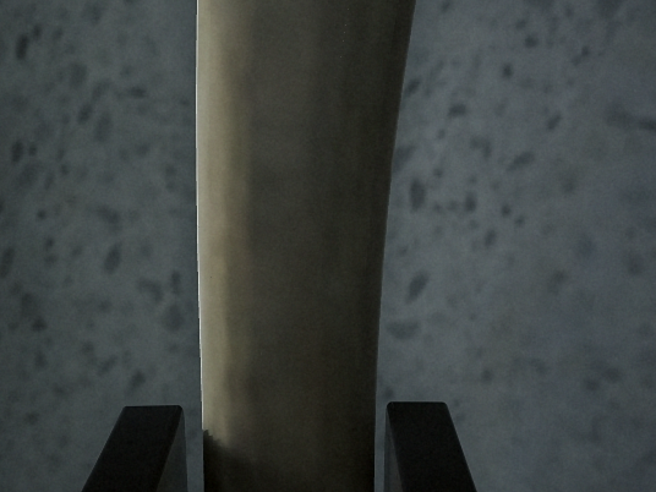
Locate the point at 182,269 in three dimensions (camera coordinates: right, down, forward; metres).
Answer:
(-0.024, 0.004, 0.157)

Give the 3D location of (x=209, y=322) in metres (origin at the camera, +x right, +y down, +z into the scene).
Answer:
(-0.013, 0.008, 0.101)

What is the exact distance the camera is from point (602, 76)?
5.88 inches

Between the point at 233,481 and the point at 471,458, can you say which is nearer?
the point at 233,481

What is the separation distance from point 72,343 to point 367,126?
0.086 m

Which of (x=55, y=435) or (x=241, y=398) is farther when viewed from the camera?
(x=55, y=435)

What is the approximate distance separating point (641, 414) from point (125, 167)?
98mm

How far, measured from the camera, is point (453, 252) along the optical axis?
157 millimetres

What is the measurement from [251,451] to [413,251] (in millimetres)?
63

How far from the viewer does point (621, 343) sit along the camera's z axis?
6.35 inches

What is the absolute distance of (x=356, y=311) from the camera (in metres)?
0.100

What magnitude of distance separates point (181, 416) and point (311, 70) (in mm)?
43

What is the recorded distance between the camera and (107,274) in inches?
6.18

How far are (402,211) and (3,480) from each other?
86 millimetres

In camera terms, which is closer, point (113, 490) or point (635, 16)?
point (113, 490)

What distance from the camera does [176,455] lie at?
0.103 metres

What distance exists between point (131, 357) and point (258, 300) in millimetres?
70

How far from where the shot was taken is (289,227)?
3.80 inches

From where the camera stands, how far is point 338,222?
3.81 inches

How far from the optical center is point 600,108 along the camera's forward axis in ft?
0.494

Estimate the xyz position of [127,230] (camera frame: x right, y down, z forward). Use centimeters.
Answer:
(-3.3, -0.3, 15.5)
